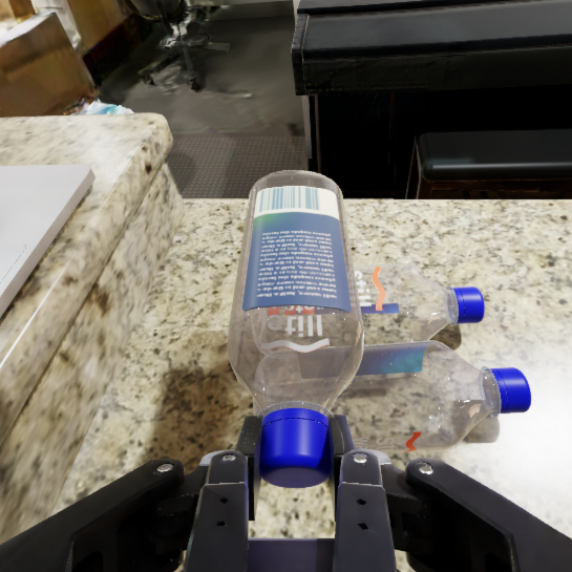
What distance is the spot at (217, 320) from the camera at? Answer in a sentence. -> Its depth is about 15in.
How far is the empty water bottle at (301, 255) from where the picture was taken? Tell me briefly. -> Around 8in.
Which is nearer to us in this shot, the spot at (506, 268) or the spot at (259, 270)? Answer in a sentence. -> The nearer one is the spot at (259, 270).
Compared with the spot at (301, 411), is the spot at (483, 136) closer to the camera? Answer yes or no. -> No.
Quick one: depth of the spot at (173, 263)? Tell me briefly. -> Estimated at 17in.
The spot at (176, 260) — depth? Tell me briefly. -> Depth: 17in.
